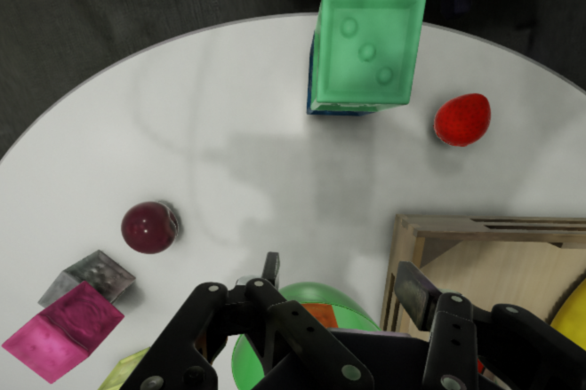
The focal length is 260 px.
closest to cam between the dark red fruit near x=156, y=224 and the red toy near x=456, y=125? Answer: the red toy
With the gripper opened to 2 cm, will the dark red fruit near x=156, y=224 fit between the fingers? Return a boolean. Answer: false
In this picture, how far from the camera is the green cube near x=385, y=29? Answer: 14.4 cm
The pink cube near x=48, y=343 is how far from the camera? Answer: 22.4 cm
